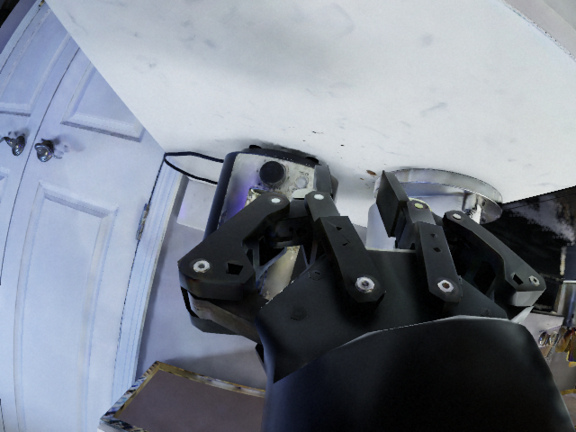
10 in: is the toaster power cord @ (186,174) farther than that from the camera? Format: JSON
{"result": true}

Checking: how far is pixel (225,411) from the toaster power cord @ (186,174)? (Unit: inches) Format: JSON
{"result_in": 20}

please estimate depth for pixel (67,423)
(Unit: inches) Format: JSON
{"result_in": 23}

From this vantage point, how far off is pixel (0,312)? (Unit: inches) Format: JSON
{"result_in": 22}

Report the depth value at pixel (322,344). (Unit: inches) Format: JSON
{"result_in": 3}

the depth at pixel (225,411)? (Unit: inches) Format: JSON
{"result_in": 21}

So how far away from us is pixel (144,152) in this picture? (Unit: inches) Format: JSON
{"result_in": 28}

